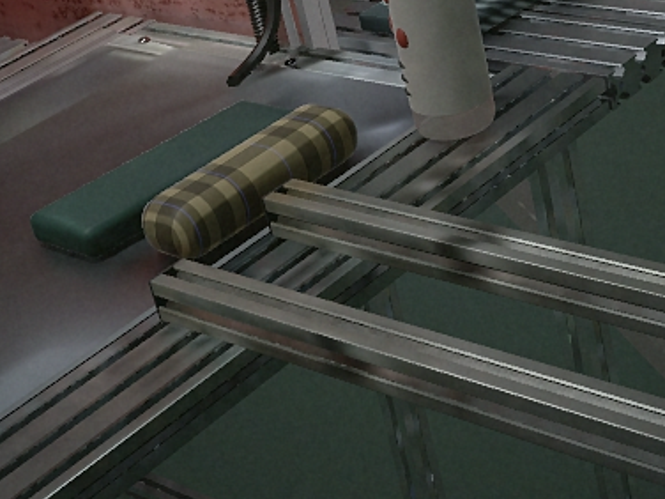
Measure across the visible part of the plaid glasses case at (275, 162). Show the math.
Real size ~ 17.1 cm
Opposite edges: (150, 245), (348, 114)
Apparent size = sqrt((348 - 150)**2 + (245 - 114)**2) = 237 px
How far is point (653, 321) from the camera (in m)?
0.929
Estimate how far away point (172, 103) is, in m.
1.366
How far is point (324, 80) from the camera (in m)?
1.348
